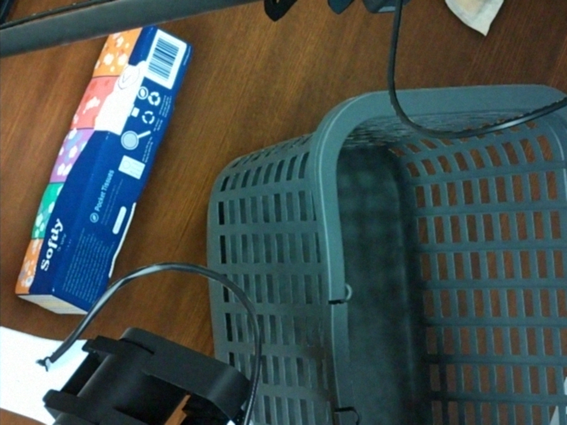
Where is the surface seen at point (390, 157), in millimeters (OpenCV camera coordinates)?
(105, -54, 2151)

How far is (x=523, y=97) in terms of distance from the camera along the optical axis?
193.8cm

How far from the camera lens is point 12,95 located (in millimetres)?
1976

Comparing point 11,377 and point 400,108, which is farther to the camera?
point 11,377

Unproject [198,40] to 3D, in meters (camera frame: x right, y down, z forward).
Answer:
(-0.080, -0.163, 2.084)

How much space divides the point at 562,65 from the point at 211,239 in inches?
19.36

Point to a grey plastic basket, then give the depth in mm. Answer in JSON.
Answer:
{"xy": [298, 259], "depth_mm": 1900}

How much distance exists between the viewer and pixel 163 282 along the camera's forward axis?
2.056 metres

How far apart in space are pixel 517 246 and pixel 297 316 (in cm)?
22.2

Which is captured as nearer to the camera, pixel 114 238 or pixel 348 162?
pixel 114 238

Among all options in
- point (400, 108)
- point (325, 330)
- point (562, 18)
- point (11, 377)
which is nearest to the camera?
point (400, 108)

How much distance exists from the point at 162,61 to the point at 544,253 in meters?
0.537

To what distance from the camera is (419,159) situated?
2.130 m

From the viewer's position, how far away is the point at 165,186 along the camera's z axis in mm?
2060

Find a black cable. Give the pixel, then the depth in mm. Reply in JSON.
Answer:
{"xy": [396, 106], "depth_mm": 1242}

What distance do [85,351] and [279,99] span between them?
603mm

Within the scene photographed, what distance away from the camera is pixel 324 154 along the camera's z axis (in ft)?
5.981

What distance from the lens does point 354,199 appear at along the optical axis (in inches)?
84.48

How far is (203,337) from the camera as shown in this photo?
81.80 inches
